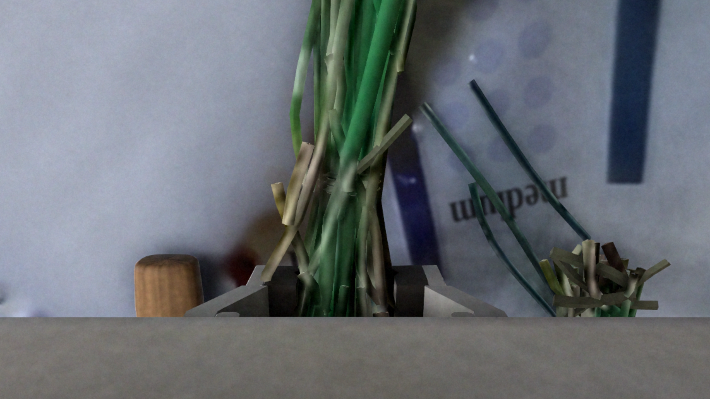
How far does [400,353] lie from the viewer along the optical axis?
0.08 metres

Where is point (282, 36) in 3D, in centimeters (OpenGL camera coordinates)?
(-2.8, 6.1, -16.6)

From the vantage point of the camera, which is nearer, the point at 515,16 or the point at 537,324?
the point at 537,324

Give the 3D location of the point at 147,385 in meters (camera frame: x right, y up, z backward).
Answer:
(-0.034, -0.031, -0.072)

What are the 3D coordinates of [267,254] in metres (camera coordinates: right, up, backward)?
(-0.038, -0.024, -0.193)

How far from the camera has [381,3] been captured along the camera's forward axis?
0.366 ft

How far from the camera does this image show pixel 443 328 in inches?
3.48

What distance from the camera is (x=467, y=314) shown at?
0.11 metres

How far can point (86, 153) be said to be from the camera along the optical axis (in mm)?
190

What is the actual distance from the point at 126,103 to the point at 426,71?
0.12 metres

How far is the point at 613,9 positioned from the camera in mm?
136

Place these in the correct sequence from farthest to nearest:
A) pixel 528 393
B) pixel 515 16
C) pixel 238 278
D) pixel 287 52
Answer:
1. pixel 238 278
2. pixel 287 52
3. pixel 515 16
4. pixel 528 393

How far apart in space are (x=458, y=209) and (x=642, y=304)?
0.233 feet

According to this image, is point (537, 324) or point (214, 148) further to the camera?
point (214, 148)

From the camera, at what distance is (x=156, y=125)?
0.18 m

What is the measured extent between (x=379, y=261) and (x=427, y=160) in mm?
57

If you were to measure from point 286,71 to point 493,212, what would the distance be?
9.9 centimetres

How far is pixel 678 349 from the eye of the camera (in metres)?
0.08

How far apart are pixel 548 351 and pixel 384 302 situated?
58mm

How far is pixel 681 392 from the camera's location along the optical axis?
72 millimetres

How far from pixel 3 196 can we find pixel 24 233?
19mm

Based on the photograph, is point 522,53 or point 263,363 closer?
point 263,363

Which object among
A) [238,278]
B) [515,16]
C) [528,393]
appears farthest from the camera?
[238,278]
